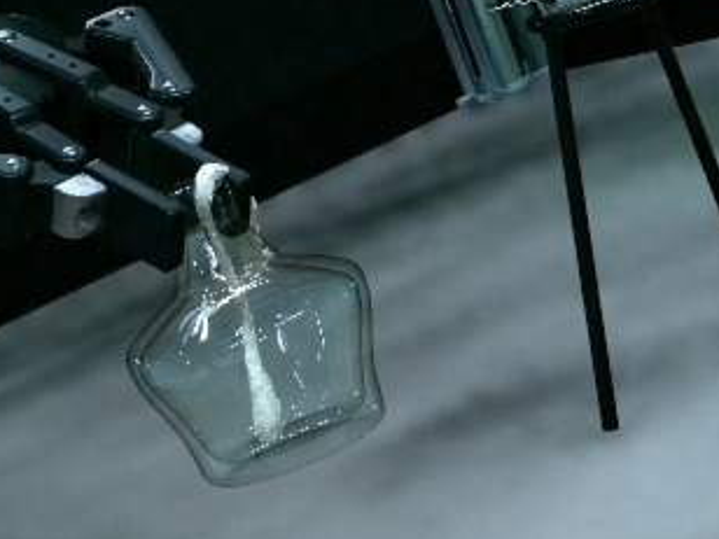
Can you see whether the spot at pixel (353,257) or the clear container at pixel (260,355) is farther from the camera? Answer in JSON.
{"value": "spot at pixel (353,257)"}
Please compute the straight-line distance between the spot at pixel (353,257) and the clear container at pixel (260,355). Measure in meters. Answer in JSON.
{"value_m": 0.59}
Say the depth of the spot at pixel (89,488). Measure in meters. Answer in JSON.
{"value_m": 1.31}
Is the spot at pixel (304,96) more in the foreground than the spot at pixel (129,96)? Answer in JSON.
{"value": false}
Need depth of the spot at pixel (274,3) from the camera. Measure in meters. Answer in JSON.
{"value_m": 1.97}
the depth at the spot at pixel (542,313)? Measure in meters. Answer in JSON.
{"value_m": 1.31}
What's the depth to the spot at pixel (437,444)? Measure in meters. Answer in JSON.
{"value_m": 1.16}
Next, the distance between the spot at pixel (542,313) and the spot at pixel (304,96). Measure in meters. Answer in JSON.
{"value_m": 0.68}
